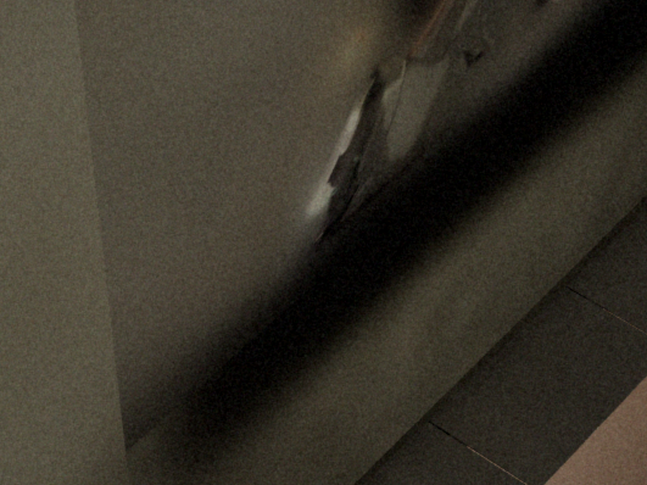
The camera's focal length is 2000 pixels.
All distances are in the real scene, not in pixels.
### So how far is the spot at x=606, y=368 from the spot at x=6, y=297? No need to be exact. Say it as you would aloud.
one hundred sixty-eight centimetres

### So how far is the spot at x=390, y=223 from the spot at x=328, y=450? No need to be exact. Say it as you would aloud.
forty-seven centimetres

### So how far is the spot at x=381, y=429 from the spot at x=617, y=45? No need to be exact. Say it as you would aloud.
eighty-three centimetres

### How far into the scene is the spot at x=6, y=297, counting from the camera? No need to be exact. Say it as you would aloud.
two hundred forty-eight centimetres

